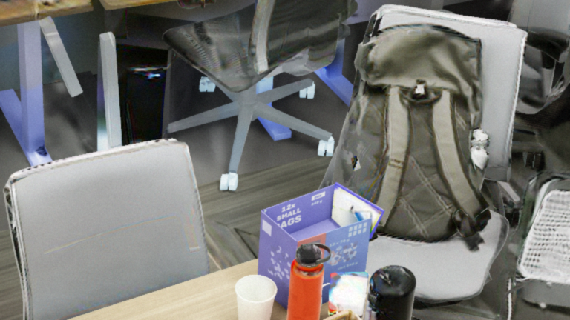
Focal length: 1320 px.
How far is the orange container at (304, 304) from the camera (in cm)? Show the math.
Actual size ≈ 7.2 cm
Edges: (289, 289), (322, 291)
Size in the image = √((322 − 289)² + (291 − 289)²) = 33 px
Depth = focal length × actual size ÷ size in the image = 1320 × 7.2 ÷ 33 = 288.0 cm
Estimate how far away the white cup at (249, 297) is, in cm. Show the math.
Actual size ≈ 8.5 cm
Edges: (236, 297), (274, 297)
Size in the image = 274 − 236 = 38 px
Depth = focal length × actual size ÷ size in the image = 1320 × 8.5 ÷ 38 = 295.3 cm
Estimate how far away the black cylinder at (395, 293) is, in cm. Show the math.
Actual size ≈ 10.4 cm
Edges: (368, 290), (414, 296)
Size in the image = √((414 − 368)² + (296 − 290)²) = 46 px
Depth = focal length × actual size ÷ size in the image = 1320 × 10.4 ÷ 46 = 298.4 cm
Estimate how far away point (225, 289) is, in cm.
314.6
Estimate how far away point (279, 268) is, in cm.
305.8
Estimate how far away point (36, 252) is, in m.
2.987
